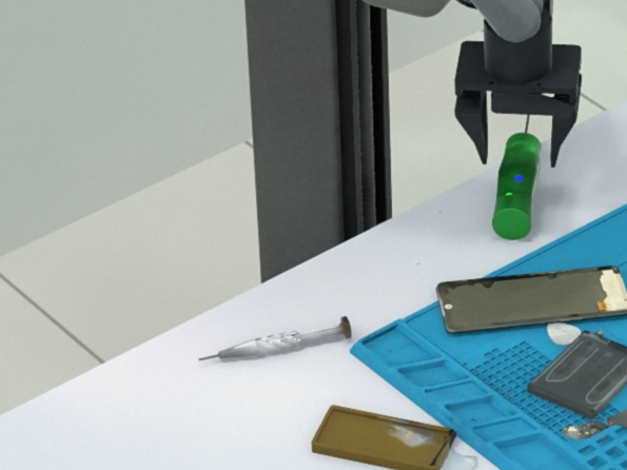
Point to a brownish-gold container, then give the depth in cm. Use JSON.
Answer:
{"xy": [386, 438], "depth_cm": 249.6}

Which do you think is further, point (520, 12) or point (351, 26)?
point (351, 26)

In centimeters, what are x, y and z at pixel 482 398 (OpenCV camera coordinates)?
(13.5, 13.1, 253.0)

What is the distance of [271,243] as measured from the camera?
10.847 ft

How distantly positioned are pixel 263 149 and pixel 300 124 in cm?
6.2

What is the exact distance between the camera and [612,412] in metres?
2.52

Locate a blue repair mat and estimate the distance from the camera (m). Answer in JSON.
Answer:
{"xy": [466, 375], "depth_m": 2.553}

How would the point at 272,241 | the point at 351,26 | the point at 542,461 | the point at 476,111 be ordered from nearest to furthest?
the point at 542,461 → the point at 476,111 → the point at 351,26 → the point at 272,241

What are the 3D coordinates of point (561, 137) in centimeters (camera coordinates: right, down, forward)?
(20.8, -8.2, 266.3)

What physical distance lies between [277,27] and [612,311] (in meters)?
0.65

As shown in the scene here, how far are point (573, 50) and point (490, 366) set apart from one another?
0.29 m

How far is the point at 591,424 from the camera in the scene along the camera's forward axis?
98.57 inches

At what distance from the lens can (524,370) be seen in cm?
256.3

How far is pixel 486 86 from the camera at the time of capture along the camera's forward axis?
8.636ft

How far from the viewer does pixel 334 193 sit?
322.3cm

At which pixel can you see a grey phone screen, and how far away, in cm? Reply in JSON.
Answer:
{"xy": [483, 300], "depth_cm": 262.8}

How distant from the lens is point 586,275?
8.698ft

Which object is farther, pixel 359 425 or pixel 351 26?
pixel 351 26

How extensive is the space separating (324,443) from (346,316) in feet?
0.47

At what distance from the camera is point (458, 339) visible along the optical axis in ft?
8.51
